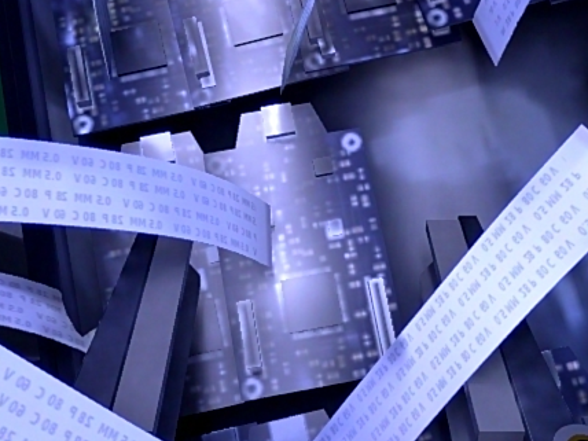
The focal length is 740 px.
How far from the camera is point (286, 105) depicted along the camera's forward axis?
0.189m

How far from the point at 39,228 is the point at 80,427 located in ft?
0.277

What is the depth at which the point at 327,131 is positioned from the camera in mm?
199

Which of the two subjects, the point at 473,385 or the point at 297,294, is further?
the point at 297,294

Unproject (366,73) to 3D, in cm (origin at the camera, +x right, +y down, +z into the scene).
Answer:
(2.0, -4.0, 20.1)

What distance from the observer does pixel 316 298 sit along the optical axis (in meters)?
0.179

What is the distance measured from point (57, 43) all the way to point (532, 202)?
0.443 feet

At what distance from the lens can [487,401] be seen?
0.128 metres

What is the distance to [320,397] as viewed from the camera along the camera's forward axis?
186mm

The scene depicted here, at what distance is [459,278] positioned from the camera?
13.4 cm

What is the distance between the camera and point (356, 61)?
187mm

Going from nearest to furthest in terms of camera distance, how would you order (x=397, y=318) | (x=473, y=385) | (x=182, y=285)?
(x=473, y=385) < (x=182, y=285) < (x=397, y=318)

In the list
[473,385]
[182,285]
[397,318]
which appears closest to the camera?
[473,385]

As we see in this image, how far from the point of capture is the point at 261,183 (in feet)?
0.613

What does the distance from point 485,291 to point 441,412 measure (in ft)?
0.174

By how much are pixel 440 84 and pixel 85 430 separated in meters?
0.131

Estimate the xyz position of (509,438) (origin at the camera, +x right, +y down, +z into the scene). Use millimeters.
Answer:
(36, 36, 124)

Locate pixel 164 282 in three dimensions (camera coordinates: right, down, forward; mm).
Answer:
(-27, 13, 154)

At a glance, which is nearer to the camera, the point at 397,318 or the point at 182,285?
the point at 182,285

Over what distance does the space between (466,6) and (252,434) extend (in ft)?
0.387

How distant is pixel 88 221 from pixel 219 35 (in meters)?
0.074

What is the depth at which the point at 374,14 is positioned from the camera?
190mm
